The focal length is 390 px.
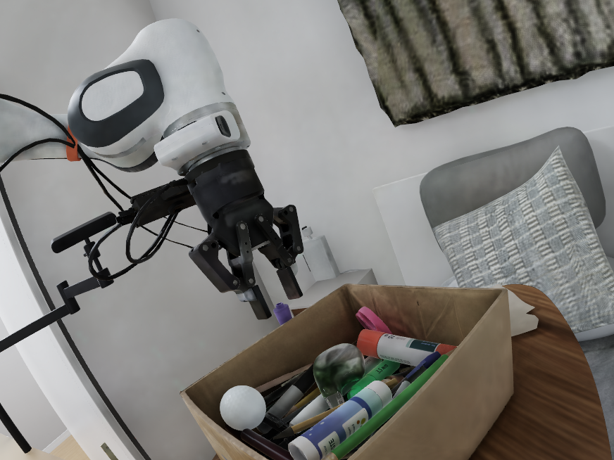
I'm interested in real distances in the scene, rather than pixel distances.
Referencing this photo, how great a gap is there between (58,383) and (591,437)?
2.001m

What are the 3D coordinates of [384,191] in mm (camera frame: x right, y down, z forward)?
(306, -154, 1522)

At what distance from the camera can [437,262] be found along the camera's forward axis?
150.0 centimetres

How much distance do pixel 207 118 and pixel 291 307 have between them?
1450 millimetres

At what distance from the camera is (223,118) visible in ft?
1.204

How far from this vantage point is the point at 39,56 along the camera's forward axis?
1.366 metres

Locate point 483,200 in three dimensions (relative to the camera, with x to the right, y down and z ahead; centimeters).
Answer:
(56.0, -10.2, 116.0)

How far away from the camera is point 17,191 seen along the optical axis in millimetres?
1231

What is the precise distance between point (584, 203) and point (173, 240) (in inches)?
65.29

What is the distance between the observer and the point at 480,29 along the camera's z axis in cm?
115.8

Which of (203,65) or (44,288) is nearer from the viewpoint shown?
(203,65)

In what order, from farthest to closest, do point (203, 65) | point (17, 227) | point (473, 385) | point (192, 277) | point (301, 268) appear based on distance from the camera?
point (301, 268)
point (192, 277)
point (17, 227)
point (203, 65)
point (473, 385)

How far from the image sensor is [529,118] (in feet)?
3.995

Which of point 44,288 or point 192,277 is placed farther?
point 192,277

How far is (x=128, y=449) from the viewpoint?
1.308 meters

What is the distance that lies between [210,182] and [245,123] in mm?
1592

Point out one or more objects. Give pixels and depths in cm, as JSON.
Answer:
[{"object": "white golf ball", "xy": [243, 401], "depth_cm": 31.2}]

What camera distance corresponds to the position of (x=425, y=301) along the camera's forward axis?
370 millimetres
